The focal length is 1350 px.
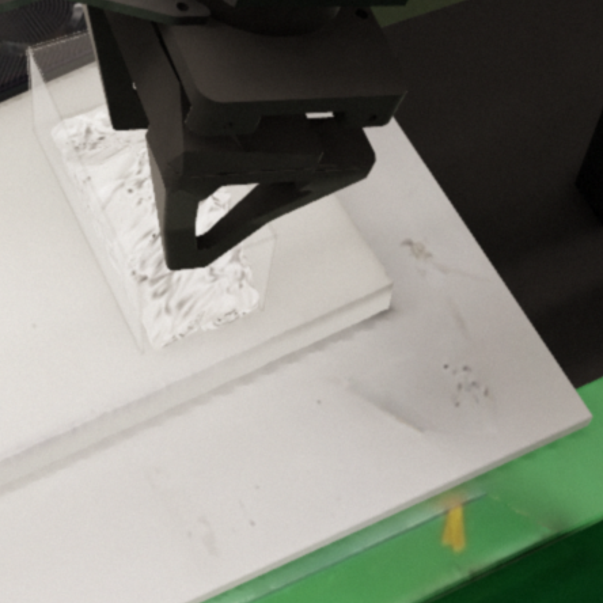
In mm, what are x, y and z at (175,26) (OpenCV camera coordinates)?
(-33, -73, 360)

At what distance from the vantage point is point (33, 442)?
0.520 m

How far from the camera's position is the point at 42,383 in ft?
1.752

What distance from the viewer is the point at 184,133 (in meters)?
0.362

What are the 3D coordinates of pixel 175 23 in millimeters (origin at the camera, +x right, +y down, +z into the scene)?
(-33, -73, 360)

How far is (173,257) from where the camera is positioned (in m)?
0.432

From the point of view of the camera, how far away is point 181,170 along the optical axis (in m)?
0.366

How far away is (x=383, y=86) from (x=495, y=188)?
2.744ft

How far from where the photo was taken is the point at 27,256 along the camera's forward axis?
565 millimetres

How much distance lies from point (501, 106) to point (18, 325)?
782 mm

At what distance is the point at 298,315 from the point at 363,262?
3.8cm

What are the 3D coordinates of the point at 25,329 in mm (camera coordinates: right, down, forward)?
(-113, 11, 546)

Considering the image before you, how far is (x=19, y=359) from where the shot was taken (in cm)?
53.9

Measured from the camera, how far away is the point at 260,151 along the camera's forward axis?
37.6cm

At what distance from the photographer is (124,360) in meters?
0.541
